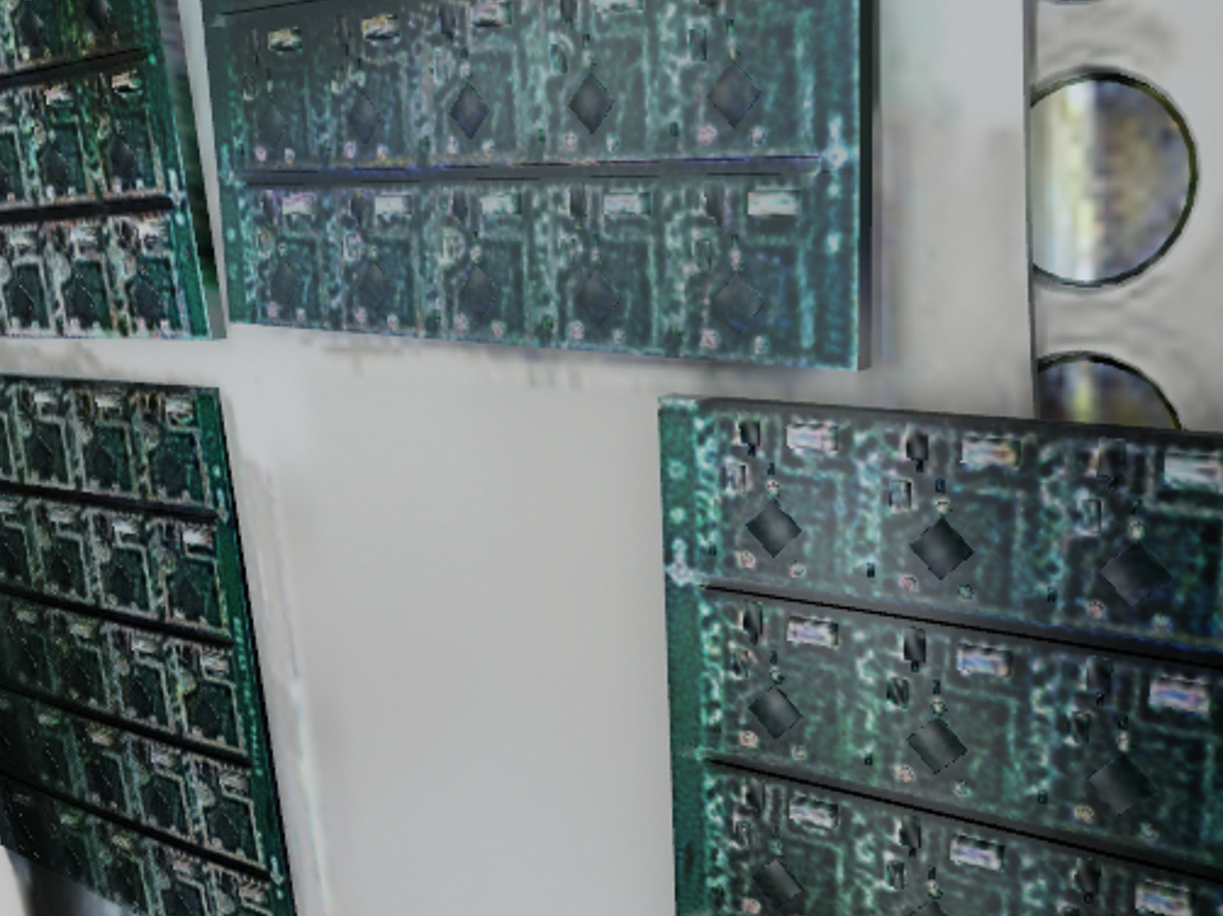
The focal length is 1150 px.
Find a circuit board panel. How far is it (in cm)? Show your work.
Location: (144, 805)
Edge pixels: (57, 375), (136, 913)
Span in the image = sqrt((136 - 57)^2 + (913 - 375)^2) = 544 px
Actual span: about 11.6 cm
Distance from the camera = focal length * actual span / span in the image = 1150 * 11.6 / 544 = 24.5 cm
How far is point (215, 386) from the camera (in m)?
0.197
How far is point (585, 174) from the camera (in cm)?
14.2
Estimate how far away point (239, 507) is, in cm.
20.1
